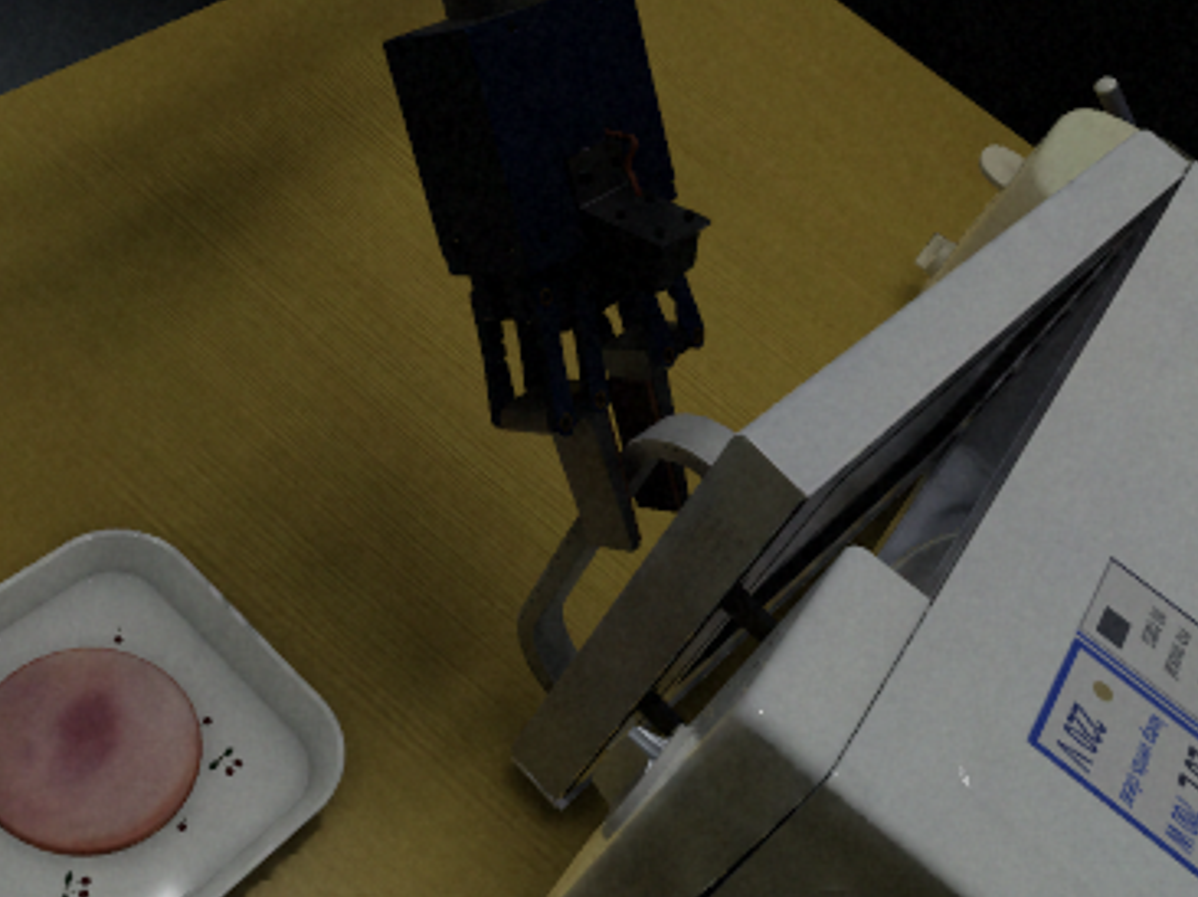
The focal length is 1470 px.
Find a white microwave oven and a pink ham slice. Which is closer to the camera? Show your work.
White microwave oven: pixel (1157, 685), depth ~ 45.7 cm
Pink ham slice: pixel (57, 738), depth ~ 56.5 cm
Compare the depths: 45.7 < 56.5
Closer: white microwave oven
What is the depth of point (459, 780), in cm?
62.8
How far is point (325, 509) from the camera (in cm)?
68.9
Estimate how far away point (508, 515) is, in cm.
72.7
